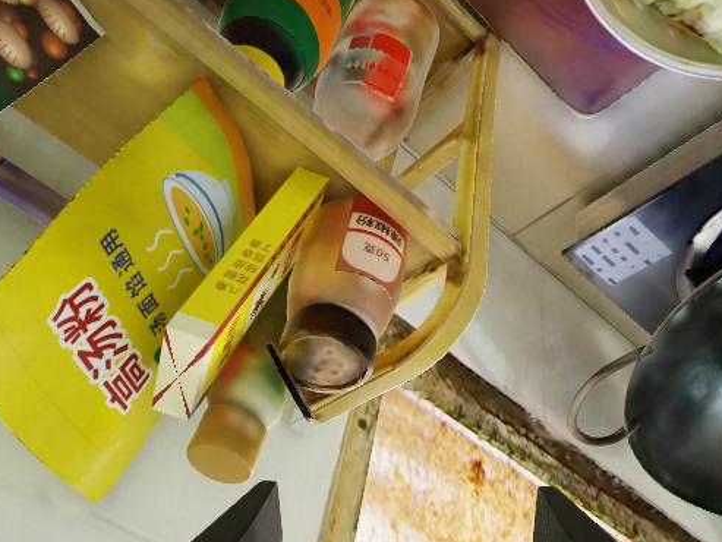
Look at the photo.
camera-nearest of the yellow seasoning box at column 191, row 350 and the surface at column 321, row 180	yellow seasoning box at column 191, row 350
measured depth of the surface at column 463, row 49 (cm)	59.1
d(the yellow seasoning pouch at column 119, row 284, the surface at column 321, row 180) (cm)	12.4
